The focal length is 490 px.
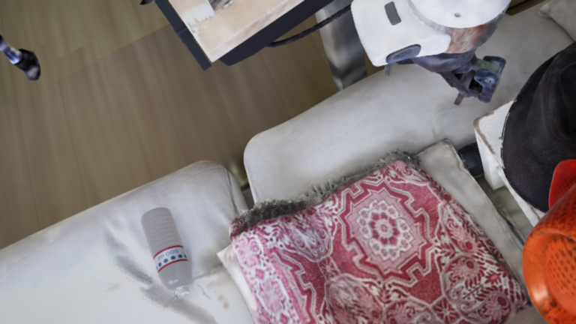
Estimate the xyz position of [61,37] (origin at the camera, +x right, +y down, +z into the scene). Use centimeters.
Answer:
(-93.5, -51.2, 202.8)

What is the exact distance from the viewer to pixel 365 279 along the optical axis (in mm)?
853

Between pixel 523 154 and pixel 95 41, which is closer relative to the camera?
pixel 523 154

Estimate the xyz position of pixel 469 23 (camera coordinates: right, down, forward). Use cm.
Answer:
(14.4, -11.0, 39.2)

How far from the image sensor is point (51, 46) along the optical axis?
202.2 centimetres

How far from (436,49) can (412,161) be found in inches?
20.20

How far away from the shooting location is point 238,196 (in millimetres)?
1159

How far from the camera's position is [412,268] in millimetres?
839

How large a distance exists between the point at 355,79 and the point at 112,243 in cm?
74.3

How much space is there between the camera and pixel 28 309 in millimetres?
1068

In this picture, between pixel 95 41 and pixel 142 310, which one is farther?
pixel 95 41

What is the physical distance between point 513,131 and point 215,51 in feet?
1.569

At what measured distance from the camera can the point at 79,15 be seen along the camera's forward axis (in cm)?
205.3

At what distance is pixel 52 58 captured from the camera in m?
1.997

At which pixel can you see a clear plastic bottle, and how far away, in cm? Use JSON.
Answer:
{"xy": [172, 272], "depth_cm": 97.2}

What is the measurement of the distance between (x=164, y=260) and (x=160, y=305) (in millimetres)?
103

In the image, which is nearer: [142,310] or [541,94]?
[541,94]

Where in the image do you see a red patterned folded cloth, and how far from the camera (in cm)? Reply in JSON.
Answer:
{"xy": [380, 220], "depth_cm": 87.8}

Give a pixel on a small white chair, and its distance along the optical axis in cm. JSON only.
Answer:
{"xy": [485, 123], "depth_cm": 75.4}

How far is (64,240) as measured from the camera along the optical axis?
3.661 feet
